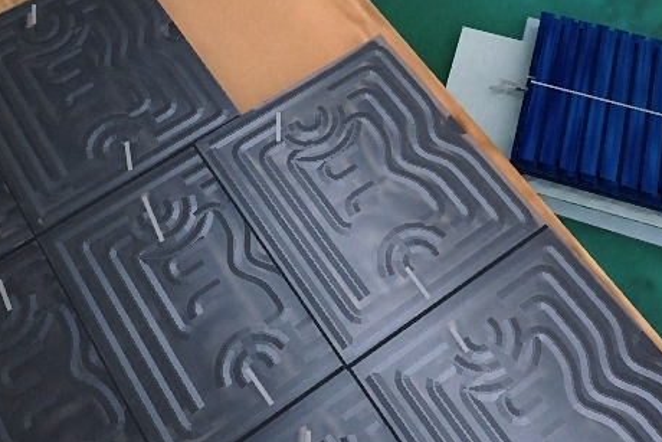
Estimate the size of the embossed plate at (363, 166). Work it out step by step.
Actual size ≈ 7.9 cm
Opposite edges: (295, 83), (448, 299)
Size in pixels = sqrt((448 - 295)^2 + (299 - 83)^2) = 265 px
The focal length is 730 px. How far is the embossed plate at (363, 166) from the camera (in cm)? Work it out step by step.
Distance from the camera = focal length * actual size / size in pixels = 730 * 7.9 / 265 = 21.8 cm
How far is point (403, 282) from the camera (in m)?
0.198
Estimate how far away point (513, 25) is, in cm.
30.6
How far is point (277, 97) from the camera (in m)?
0.224
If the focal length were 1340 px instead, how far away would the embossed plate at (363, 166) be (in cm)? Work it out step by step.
Distance from the camera = focal length * actual size / size in pixels = 1340 * 7.9 / 265 = 39.9 cm
